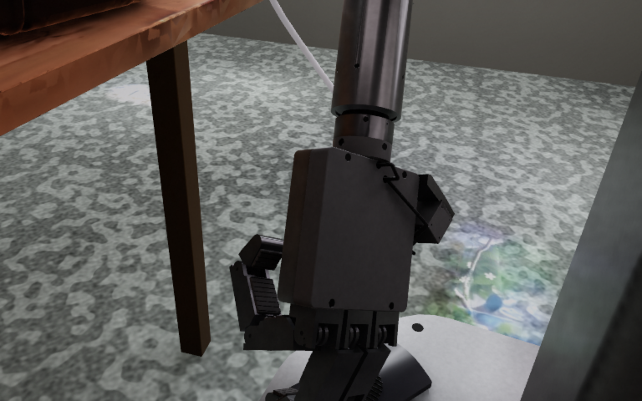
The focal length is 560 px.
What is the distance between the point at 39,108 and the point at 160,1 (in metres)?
0.151

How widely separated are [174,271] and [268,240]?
0.628 metres

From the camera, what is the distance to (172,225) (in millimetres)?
929

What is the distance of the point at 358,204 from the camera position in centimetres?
36.6

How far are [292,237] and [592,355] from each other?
0.200 meters

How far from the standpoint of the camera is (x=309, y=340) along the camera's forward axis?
34.2 cm

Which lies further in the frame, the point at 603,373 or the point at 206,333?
the point at 206,333

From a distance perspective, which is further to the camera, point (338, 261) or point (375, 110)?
point (375, 110)

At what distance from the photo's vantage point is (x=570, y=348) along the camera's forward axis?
245 mm

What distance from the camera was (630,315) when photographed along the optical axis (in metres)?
0.178

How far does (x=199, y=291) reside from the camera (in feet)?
3.326

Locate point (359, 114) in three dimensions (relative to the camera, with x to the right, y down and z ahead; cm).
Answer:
(2.6, -5.8, 37.6)

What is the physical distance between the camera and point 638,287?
17.4 cm

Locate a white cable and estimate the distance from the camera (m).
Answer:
[313, 64], 0.498 m

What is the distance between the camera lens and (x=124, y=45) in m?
0.298

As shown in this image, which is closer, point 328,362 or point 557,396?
point 557,396

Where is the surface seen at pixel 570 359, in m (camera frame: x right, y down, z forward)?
(0.107, 0.068, 0.238)

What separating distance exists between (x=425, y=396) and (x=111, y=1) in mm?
425
